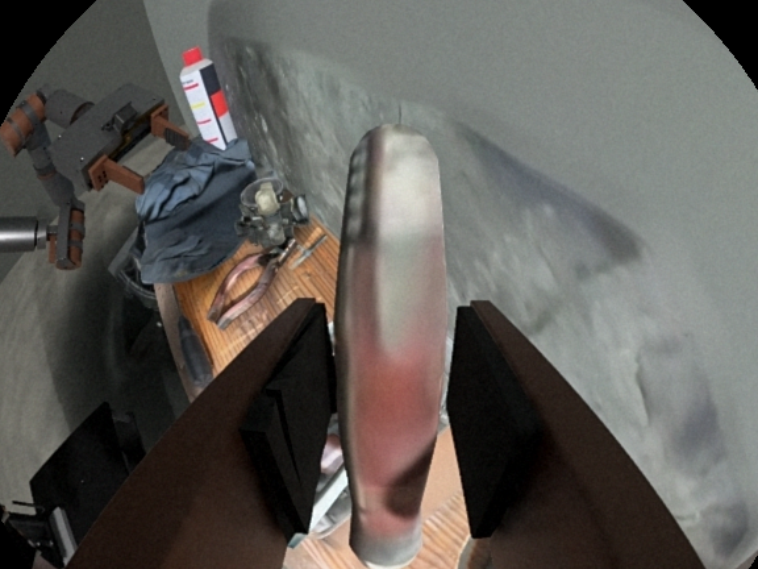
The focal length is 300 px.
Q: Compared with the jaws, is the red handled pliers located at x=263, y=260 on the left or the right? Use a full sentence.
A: To reach the red handled pliers located at x=263, y=260, the hand has to go left.
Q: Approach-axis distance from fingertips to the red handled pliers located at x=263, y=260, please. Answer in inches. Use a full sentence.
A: The forward distance from the fingertips along the gripper's pointing direction to the red handled pliers located at x=263, y=260 is 10.6 inches.
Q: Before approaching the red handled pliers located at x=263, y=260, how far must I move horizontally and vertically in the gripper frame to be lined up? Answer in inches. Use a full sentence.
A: In the gripper frame, pointing the fingers straight at the red handled pliers located at x=263, y=260 calls for a shift of 6.0 inches left and 1.3 inches down.
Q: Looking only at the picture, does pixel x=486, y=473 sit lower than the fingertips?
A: Yes.
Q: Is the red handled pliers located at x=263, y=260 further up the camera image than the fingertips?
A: Yes.
